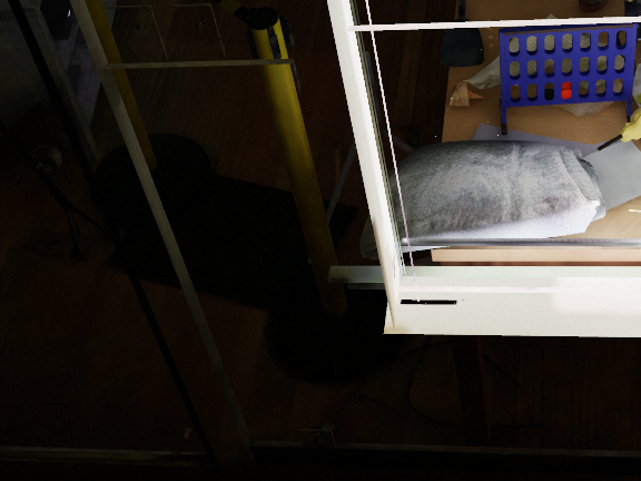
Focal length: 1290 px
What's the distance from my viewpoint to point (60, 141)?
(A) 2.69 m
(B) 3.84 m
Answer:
B
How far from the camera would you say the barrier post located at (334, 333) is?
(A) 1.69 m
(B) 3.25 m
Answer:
B
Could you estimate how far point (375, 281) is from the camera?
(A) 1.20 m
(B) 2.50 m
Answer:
B
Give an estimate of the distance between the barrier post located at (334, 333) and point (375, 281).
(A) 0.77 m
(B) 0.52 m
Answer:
A
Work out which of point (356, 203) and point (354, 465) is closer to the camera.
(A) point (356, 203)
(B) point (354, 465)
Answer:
B
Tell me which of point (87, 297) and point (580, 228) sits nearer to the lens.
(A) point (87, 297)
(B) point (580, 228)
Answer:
B
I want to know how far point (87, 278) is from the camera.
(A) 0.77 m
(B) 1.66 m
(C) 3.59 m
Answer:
C
